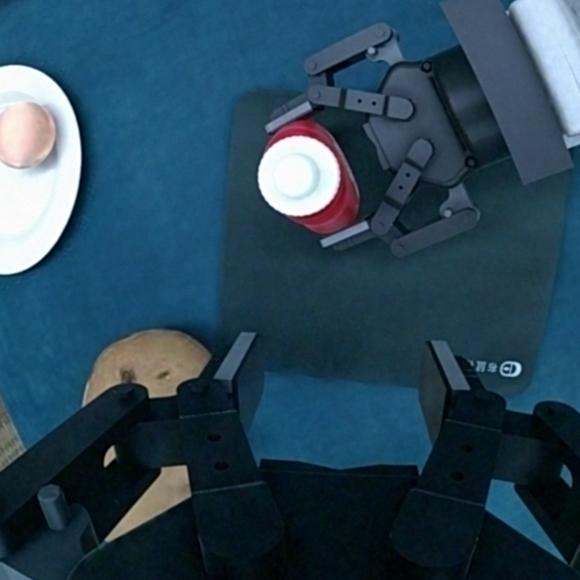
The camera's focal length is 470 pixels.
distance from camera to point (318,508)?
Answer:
It's about 7.4 centimeters away.
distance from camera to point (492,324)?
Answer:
It's about 39.3 centimeters away.
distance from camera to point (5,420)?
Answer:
It's about 74.9 centimeters away.
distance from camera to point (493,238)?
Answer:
It's about 37.6 centimeters away.
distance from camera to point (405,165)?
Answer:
It's about 26.7 centimeters away.
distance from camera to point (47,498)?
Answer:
It's about 7.2 centimeters away.
